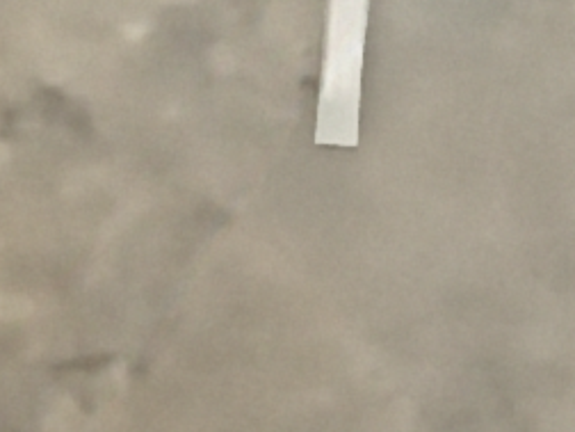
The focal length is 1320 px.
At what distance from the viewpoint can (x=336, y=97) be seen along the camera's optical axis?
1.229 ft

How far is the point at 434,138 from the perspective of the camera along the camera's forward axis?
0.375 metres

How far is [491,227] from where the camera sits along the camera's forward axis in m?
0.374

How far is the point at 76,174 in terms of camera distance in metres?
0.385

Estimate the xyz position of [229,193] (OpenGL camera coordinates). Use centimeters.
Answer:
(-1.6, 0.7, -38.1)

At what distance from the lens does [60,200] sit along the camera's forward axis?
1.267ft

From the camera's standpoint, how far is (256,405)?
1.257ft

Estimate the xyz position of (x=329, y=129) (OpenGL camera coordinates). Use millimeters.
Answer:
(12, 25, -375)

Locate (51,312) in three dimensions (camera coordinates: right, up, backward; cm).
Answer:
(-6.7, -2.7, -38.8)

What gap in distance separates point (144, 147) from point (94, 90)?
0.070 feet

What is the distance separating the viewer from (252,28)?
1.243 feet

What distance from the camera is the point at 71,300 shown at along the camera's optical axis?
0.387 meters

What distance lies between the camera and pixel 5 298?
38.9 centimetres
